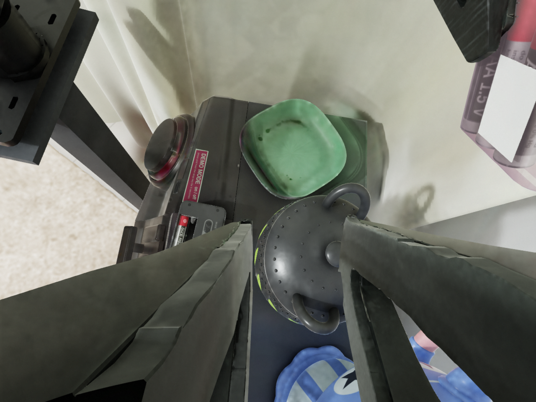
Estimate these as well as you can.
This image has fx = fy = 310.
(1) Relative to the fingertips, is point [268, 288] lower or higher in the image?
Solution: Lower.
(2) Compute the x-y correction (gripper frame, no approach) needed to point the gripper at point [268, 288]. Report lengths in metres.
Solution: Left by 0.007 m and down by 0.156 m.
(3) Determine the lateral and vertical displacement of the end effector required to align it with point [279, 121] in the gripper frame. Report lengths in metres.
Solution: Right by 0.010 m and down by 0.047 m.
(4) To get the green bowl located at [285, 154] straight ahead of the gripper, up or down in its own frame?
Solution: Down.
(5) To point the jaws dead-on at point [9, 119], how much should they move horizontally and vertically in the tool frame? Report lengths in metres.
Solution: Left by 0.272 m and down by 0.019 m.
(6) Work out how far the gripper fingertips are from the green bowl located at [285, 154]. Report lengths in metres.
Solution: Approximately 0.376 m.
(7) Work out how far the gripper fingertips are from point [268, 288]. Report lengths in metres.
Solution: Approximately 0.225 m.
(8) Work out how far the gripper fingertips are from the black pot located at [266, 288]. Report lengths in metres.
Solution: Approximately 0.228 m.
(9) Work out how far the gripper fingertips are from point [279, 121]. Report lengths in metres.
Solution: Approximately 0.398 m.
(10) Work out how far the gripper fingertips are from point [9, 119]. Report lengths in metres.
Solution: Approximately 0.376 m.
